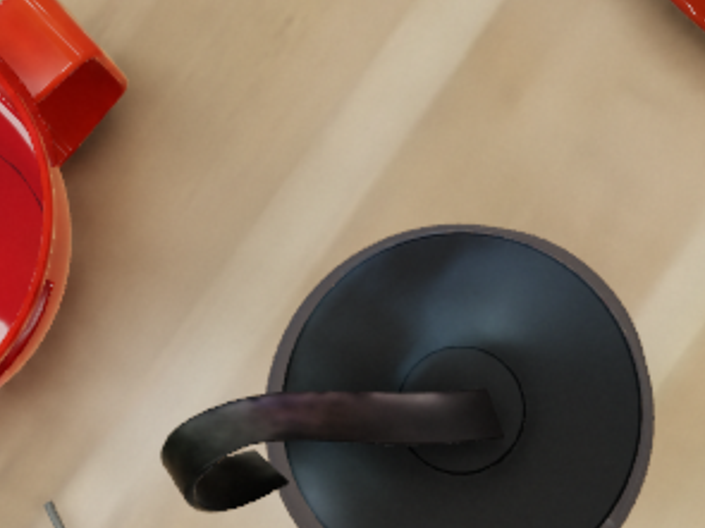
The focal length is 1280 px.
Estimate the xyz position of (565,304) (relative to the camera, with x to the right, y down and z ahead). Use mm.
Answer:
(43, 8, 258)

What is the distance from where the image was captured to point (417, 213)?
46.6 centimetres

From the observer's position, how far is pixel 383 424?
243mm

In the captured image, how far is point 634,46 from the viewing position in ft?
1.541

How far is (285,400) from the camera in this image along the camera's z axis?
23.9cm

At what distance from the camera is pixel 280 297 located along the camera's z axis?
0.465m

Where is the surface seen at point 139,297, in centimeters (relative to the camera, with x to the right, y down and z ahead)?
(-7.7, 1.2, 46.8)

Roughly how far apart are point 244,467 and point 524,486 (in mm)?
59

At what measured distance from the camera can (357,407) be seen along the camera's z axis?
0.243 meters

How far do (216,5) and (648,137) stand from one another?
0.541 ft

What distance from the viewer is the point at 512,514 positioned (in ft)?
0.828

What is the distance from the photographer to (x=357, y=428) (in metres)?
0.241

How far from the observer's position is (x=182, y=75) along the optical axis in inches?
18.87

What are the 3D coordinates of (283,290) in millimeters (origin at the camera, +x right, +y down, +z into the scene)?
(-25, 10, 465)
